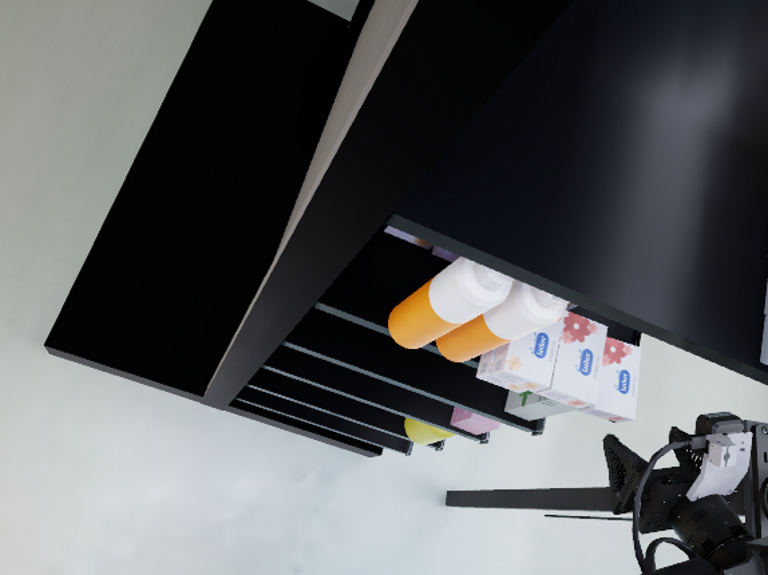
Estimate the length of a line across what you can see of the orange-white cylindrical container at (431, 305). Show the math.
Actual span ≈ 5.4 cm
Opposite edges: (420, 287), (448, 331)
Span in the image = √((448 - 420)² + (331 - 287)²) = 52 px
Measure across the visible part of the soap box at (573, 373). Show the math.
Actual span ≈ 10.3 cm
Opposite edges: (564, 402), (592, 321)
Span in the image = √((592 - 564)² + (402 - 321)²) = 86 px
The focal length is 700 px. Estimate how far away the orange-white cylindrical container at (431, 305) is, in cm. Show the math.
Depth = focal length × actual span / span in the image = 700 × 5.4 / 52 = 72.7 cm
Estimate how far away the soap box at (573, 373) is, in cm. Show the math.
Depth = focal length × actual span / span in the image = 700 × 10.3 / 86 = 83.8 cm
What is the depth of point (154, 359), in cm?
166.5
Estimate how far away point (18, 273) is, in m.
1.702
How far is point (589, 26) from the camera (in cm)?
67.3
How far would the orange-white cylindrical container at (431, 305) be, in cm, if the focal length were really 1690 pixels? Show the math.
Depth = focal length × actual span / span in the image = 1690 × 5.4 / 52 = 175.5 cm
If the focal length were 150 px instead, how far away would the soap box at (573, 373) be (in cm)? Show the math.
Depth = focal length × actual span / span in the image = 150 × 10.3 / 86 = 18.0 cm
